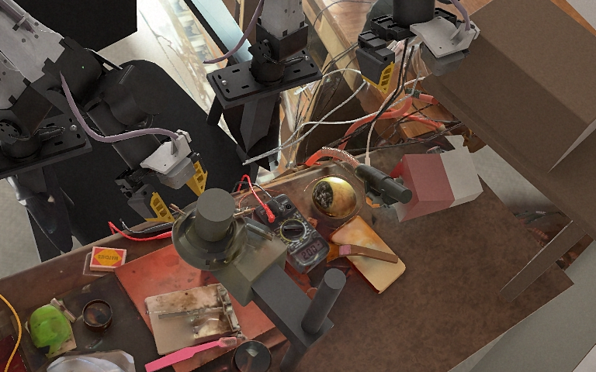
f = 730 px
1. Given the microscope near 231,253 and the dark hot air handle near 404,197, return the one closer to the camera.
microscope
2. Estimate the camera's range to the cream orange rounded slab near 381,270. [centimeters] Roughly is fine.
120
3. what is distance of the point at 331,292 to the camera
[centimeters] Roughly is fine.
83
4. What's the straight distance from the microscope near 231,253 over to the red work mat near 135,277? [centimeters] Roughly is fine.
22
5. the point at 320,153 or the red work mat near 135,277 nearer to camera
red work mat near 135,277
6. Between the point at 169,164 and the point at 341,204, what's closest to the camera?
point at 169,164
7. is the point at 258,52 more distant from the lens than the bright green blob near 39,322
Yes
